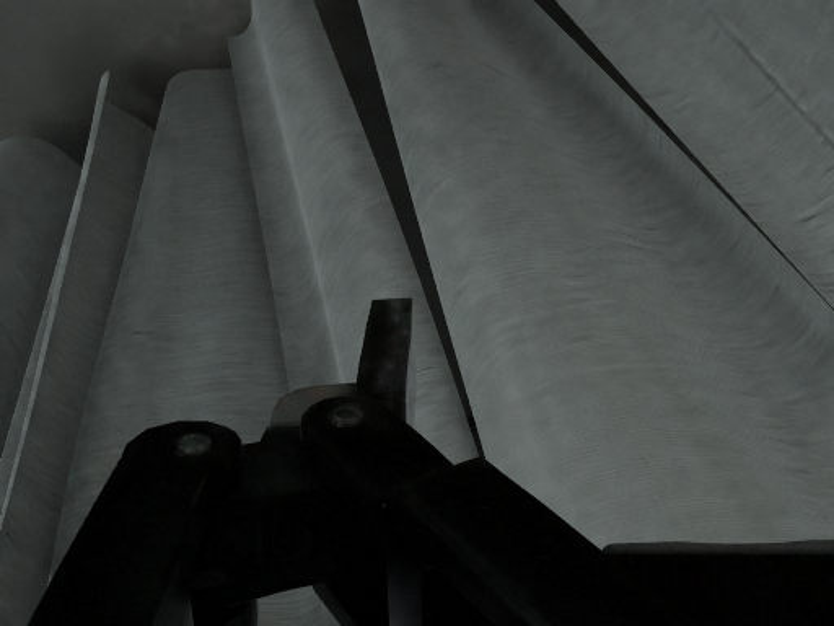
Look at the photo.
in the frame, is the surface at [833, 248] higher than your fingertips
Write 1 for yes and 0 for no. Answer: 1
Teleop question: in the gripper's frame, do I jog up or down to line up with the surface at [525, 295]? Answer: down
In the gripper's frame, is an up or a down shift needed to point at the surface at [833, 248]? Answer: down
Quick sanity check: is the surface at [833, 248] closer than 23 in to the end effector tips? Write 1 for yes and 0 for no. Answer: 1
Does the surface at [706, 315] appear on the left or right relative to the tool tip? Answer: right
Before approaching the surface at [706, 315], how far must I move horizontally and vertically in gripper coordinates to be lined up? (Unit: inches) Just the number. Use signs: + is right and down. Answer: [5.3, 6.6]
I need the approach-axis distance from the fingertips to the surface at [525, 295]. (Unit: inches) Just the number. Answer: 14.1
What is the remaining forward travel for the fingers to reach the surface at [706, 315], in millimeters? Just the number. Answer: 374
